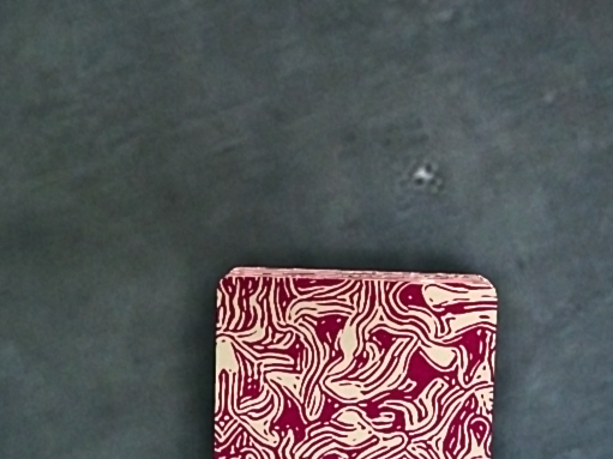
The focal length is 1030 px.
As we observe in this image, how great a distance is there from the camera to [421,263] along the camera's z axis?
22.8 centimetres

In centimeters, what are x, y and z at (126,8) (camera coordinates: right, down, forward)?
(-3.9, -4.8, 22.7)

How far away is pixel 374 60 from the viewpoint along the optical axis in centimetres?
22.5

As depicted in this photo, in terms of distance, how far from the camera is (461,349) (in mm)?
214

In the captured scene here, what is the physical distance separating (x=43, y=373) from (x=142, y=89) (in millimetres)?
68

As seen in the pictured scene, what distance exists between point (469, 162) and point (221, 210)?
0.056 metres

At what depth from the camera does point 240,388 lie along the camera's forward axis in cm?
21.7

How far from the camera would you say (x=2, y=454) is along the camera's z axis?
0.778ft

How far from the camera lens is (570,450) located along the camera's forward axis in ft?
0.753

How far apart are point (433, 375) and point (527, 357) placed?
2.7cm

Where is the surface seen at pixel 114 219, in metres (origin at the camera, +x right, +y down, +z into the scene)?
(-0.043, -0.002, 0.231)

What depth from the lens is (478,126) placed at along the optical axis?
0.737ft

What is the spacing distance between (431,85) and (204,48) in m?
0.050

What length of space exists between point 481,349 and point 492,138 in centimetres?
4.7

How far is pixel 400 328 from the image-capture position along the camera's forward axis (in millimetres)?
214

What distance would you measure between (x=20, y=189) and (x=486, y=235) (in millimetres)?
104

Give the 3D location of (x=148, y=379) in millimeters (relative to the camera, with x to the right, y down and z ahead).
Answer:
(-36, 34, 234)

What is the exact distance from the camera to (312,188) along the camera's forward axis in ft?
0.748
